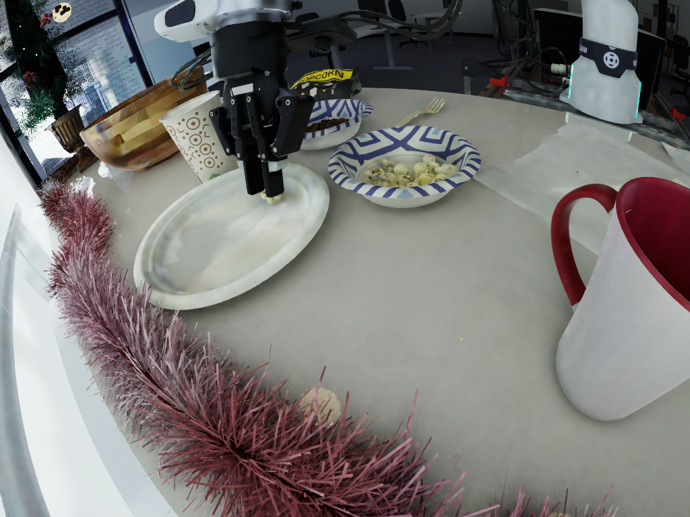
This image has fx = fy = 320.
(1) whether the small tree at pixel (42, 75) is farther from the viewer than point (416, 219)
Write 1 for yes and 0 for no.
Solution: 1
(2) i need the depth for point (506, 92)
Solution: Close to 55.2 cm.
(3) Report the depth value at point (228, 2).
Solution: 19.3 cm from the camera.
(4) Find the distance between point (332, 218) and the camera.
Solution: About 29.7 cm.
